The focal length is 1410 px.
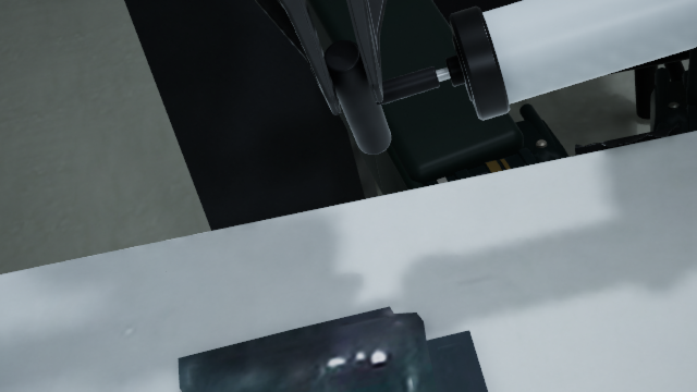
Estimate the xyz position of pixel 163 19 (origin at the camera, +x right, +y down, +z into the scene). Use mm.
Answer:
(-143, -137, 1087)

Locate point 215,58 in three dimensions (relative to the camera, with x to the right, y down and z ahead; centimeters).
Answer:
(-10.6, -10.9, 111.7)

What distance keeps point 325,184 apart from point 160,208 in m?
0.594

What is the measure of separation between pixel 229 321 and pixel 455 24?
169mm

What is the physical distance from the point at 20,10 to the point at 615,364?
68.60 inches

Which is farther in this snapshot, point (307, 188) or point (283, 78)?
point (307, 188)

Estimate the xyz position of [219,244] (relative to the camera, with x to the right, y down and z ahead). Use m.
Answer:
(-0.059, 0.022, 0.642)

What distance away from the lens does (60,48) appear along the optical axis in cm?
205.9

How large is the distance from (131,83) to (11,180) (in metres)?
0.221

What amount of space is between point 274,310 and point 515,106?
3.973 ft

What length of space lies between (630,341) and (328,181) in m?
0.676

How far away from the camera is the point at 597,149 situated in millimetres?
642

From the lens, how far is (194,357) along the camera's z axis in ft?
1.947

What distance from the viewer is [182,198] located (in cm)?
178.0

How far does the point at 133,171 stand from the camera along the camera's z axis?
183.5cm

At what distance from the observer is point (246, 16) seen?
3.581 feet

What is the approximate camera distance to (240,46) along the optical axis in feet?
3.645

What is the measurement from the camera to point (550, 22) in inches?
20.66

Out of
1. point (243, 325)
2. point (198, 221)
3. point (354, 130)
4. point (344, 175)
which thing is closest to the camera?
point (354, 130)

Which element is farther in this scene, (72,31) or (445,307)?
(72,31)

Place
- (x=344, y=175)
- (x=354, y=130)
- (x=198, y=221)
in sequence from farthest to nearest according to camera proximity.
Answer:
(x=198, y=221) → (x=344, y=175) → (x=354, y=130)

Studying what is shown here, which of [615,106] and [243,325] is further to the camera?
[615,106]

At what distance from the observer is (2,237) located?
1.793 m
